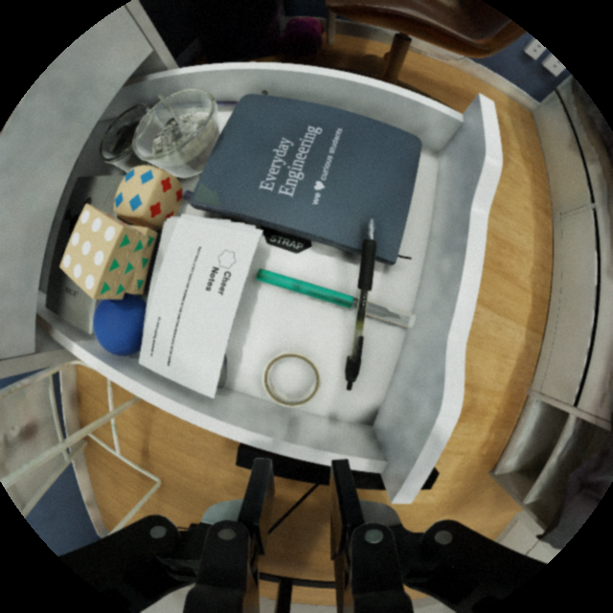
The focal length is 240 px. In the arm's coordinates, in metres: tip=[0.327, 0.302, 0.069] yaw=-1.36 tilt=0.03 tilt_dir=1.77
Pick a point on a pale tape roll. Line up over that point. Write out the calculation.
Pale tape roll: pixel (301, 401)
Going straight down, the gripper lands at: (308, 386)
Offset right in the picture ≈ -0.006 m
Offset up in the picture ≈ -0.005 m
Picture right, in the arm's axes = (cos(yaw), sin(yaw)) = (cos(-1.36), sin(-1.36)) = (0.209, -0.978)
Picture up, in the arm's axes = (-sin(yaw), cos(yaw)) = (0.978, 0.209)
Move = offset right · picture right + offset up · picture up = -0.006 · (0.209, -0.978) + (-0.005) · (0.978, 0.209) = (-0.006, 0.005) m
Target = tip + move = (0.327, 0.302) + (-0.006, 0.005) = (0.321, 0.307) m
Length of the move = √((-0.006)² + 0.005²) = 0.008 m
Already lined up (within 0.02 m)? 0.008 < 0.02, so yes
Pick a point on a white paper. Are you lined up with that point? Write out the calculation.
White paper: pixel (216, 281)
Going straight down, the gripper lands at: (308, 386)
Offset right in the picture ≈ -0.067 m
Offset up in the picture ≈ 0.091 m
Picture right, in the arm's axes = (cos(yaw), sin(yaw)) = (cos(-1.36), sin(-1.36)) = (0.209, -0.978)
Picture up, in the arm's axes = (-sin(yaw), cos(yaw)) = (0.978, 0.209)
Move = offset right · picture right + offset up · picture up = -0.067 · (0.209, -0.978) + 0.091 · (0.978, 0.209) = (0.075, 0.085) m
Target = tip + move = (0.327, 0.302) + (0.075, 0.085) = (0.402, 0.387) m
Length of the move = √(0.075² + 0.085²) = 0.113 m
Lined up (within 0.02 m)? 0.113 ≥ 0.02, so no
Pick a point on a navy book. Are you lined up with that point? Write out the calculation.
Navy book: pixel (276, 182)
Going straight down, the gripper lands at: (308, 386)
Offset right in the picture ≈ -0.026 m
Offset up in the picture ≈ 0.171 m
Picture right, in the arm's axes = (cos(yaw), sin(yaw)) = (cos(-1.36), sin(-1.36)) = (0.209, -0.978)
Picture up, in the arm's axes = (-sin(yaw), cos(yaw)) = (0.978, 0.209)
Move = offset right · picture right + offset up · picture up = -0.026 · (0.209, -0.978) + 0.171 · (0.978, 0.209) = (0.162, 0.061) m
Target = tip + move = (0.327, 0.302) + (0.162, 0.061) = (0.489, 0.363) m
Length of the move = √(0.162² + 0.061²) = 0.173 m
Lined up (within 0.02 m)? 0.173 ≥ 0.02, so no
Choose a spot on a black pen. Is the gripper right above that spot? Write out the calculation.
Black pen: pixel (356, 360)
Going straight down, the gripper lands at: (308, 386)
Offset right in the picture ≈ 0.039 m
Offset up in the picture ≈ 0.028 m
Picture right, in the arm's axes = (cos(yaw), sin(yaw)) = (cos(-1.36), sin(-1.36)) = (0.209, -0.978)
Picture up, in the arm's axes = (-sin(yaw), cos(yaw)) = (0.978, 0.209)
Move = offset right · picture right + offset up · picture up = 0.039 · (0.209, -0.978) + 0.028 · (0.978, 0.209) = (0.036, -0.032) m
Target = tip + move = (0.327, 0.302) + (0.036, -0.032) = (0.363, 0.270) m
Length of the move = √(0.036² + (-0.032)²) = 0.048 m
Lined up (within 0.02 m)? 0.048 ≥ 0.02, so no
